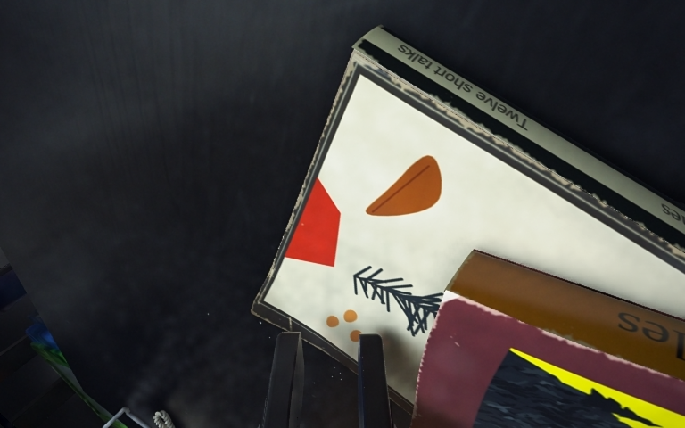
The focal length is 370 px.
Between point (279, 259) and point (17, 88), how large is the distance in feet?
0.543

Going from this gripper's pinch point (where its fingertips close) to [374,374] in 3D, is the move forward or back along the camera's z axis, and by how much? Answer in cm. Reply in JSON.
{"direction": "back", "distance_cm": 1.8}

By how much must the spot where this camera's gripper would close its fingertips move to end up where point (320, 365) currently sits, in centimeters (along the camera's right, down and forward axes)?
(-0.7, 3.2, 6.8)

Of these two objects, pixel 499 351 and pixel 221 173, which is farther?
pixel 221 173

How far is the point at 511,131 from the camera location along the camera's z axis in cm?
7.4

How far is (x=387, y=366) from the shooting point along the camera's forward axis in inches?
5.12

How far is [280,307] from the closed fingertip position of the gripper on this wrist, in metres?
0.030

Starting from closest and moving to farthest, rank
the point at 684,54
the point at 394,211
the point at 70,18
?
the point at 684,54 < the point at 394,211 < the point at 70,18

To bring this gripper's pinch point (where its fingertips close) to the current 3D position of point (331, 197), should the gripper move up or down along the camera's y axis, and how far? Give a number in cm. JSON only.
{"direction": "up", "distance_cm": 4.8}

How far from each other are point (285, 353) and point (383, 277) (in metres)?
0.035

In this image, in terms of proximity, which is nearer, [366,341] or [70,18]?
[366,341]

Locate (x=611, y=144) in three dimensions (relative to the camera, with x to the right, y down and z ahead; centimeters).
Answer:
(5.6, -1.4, 7.7)

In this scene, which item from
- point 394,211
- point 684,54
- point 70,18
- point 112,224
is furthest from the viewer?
point 112,224

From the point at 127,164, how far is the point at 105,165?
0.019m

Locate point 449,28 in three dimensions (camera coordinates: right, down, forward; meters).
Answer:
(0.023, -0.040, 0.080)

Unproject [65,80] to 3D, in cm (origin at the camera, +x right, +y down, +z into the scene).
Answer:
(-11.8, -5.7, 15.9)

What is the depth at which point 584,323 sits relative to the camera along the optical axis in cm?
7.1

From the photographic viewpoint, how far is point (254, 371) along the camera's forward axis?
0.755ft

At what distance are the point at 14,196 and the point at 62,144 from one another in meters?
0.121

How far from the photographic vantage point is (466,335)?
0.081 m

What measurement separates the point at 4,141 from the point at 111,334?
0.194 m

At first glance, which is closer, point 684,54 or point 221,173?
point 684,54

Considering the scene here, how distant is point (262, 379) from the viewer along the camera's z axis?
0.231 meters

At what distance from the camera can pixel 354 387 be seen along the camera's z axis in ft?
0.598

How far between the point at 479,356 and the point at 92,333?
0.416 meters

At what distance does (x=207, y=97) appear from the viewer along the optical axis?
0.410 ft

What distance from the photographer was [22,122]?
7.83 inches
